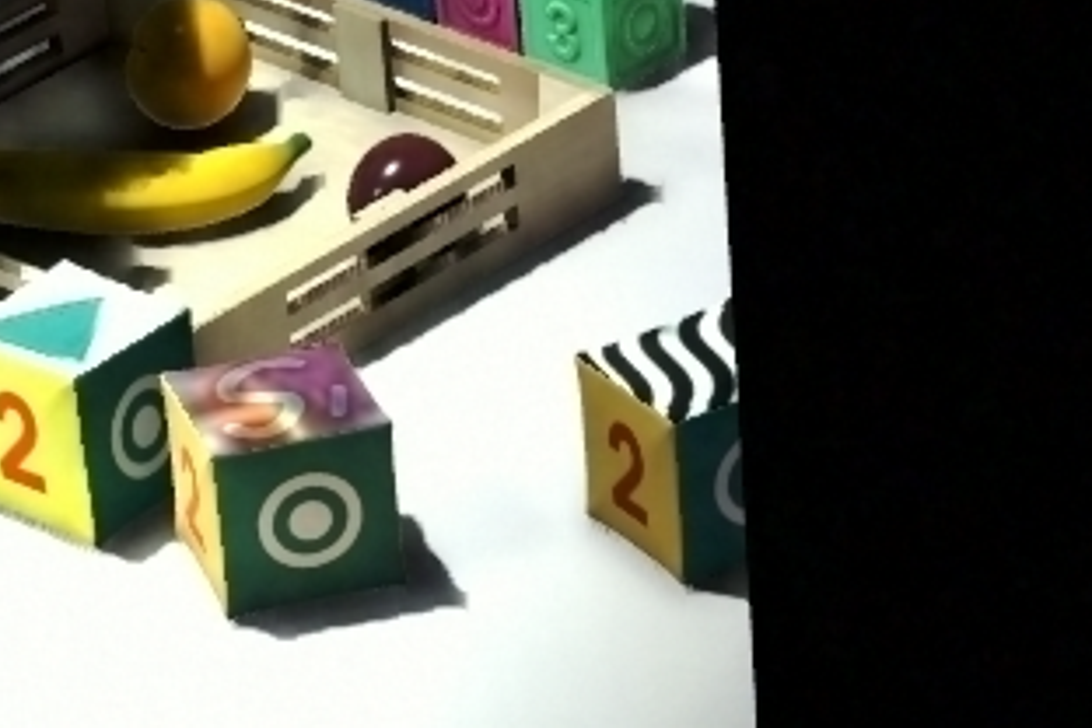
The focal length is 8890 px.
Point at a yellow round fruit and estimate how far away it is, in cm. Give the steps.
Position in the image: (173, 47)
Opposite edges: (142, 108), (234, 16)
Span in the image = √((234 - 142)² + (108 - 16)²) = 130 px
Real span ≈ 5.9 cm
Depth = focal length · real span / span in the image = 8890 · 5.9 / 130 = 403.5 cm
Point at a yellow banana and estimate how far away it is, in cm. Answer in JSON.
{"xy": [110, 190], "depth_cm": 394.4}
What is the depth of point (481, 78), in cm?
400.4
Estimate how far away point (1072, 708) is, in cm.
237.6
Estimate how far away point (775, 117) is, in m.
2.407
